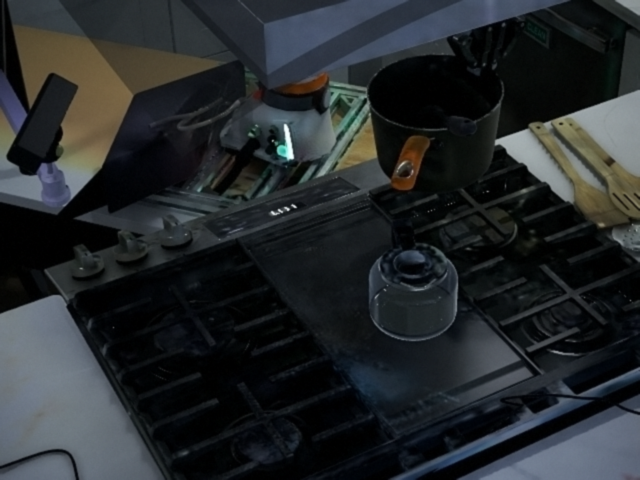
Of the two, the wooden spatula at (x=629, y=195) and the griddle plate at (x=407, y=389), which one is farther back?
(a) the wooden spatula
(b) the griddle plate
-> (a)
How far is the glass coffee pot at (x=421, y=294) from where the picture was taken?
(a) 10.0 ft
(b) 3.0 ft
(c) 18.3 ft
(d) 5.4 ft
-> (d)
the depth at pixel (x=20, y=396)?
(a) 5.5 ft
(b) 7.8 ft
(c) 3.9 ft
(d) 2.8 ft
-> (a)
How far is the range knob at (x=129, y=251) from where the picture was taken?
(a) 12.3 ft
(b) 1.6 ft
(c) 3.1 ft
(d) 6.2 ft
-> (d)
